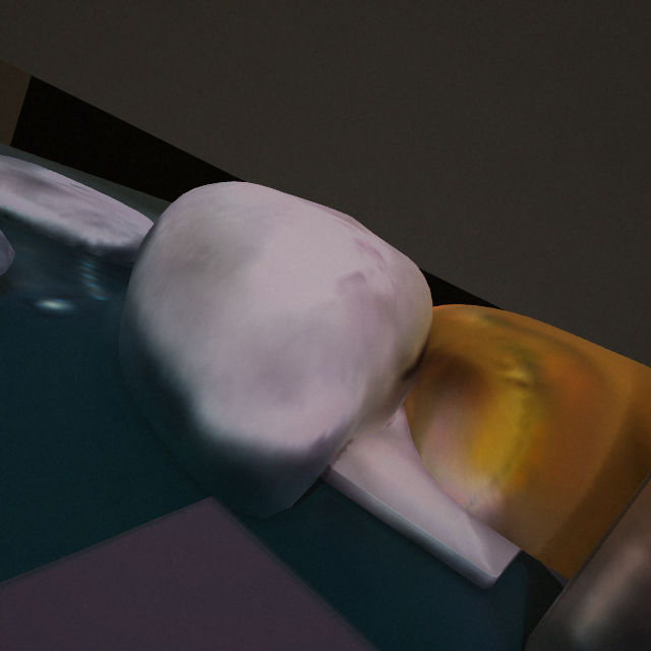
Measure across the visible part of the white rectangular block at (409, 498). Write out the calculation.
Actual size ≈ 10.7 cm
Opposite edges: (358, 436), (482, 588)
Size in the image = √((482 - 358)² + (588 - 436)²) = 196 px
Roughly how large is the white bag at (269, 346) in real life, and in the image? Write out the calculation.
Actual size ≈ 19.4 cm
Opposite edges: (138, 251), (382, 428)
Size in the image = √((382 - 138)² + (428 - 251)²) = 301 px
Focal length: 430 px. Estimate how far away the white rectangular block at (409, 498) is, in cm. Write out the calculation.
Distance = focal length × actual size / size in the image = 430 × 10.7 / 196 = 23.5 cm
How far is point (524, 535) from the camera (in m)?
0.244
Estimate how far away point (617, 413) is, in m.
0.243
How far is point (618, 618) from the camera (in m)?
0.149
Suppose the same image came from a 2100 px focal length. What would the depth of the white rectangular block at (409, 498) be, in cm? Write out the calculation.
Distance = focal length × actual size / size in the image = 2100 × 10.7 / 196 = 114.6 cm
